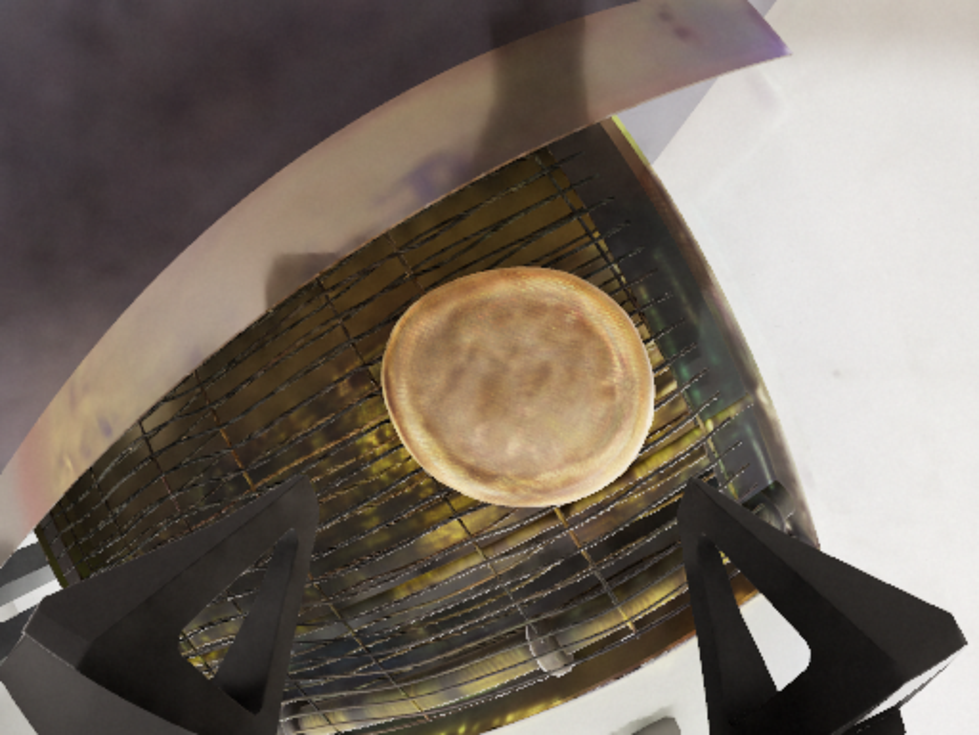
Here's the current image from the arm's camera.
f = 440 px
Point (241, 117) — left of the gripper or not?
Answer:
yes
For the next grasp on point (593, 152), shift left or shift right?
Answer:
My answer: right.
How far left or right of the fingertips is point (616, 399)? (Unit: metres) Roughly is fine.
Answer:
That's 0.05 m right.
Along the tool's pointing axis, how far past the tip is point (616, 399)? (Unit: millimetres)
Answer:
Looks like 70 mm.
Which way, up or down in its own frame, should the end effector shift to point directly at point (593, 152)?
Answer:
For pointing at point (593, 152), the required vertical shift in the gripper's own frame is up.
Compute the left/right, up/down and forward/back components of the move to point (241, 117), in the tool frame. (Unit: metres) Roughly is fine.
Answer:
Go 0.07 m left, 0.10 m up and 0.02 m forward.
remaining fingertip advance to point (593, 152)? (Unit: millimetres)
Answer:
That'd be 138 mm.
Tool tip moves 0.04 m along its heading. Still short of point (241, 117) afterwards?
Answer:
no
